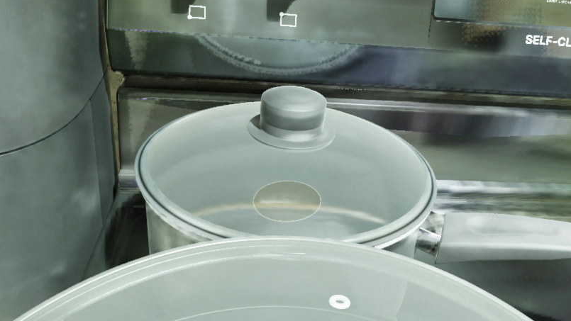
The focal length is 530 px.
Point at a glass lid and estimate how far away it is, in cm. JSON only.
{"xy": [322, 162], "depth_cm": 31.7}
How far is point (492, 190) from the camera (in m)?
0.521
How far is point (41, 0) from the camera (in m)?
0.325
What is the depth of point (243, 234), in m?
0.273
